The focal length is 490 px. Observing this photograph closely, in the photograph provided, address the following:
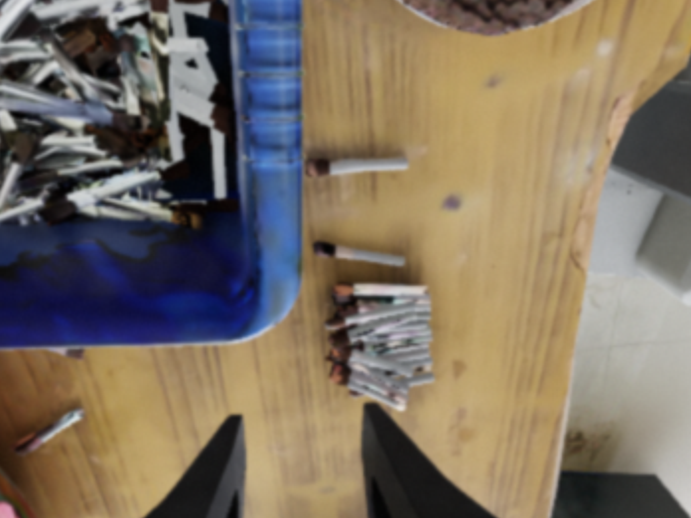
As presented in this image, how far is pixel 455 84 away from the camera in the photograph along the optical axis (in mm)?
169

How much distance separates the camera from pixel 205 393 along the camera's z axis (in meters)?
0.214

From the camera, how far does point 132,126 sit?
5.11 inches

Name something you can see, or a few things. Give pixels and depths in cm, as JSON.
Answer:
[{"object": "blue rectangular tub", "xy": [169, 304], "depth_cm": 11.6}, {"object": "small white stick", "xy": [328, 253], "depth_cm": 18.6}]

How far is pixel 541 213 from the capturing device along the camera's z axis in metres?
0.194

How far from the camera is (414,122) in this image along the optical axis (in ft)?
0.568

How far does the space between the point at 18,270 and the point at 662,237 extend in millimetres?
903

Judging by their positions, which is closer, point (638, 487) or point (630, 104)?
point (630, 104)

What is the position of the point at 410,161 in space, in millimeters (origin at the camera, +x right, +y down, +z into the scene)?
(23, -35, 179)

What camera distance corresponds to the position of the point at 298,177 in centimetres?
10.5

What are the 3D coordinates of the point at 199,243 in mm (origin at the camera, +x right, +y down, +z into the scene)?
(-43, -5, 140)

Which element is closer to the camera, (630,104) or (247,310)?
(247,310)

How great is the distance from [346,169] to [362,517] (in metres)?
0.189

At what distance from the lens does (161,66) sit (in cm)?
12.6

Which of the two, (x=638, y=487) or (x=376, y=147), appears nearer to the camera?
(x=376, y=147)

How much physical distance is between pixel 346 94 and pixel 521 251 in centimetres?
9.2

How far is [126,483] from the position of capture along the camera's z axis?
0.764 feet

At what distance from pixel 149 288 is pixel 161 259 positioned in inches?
0.56
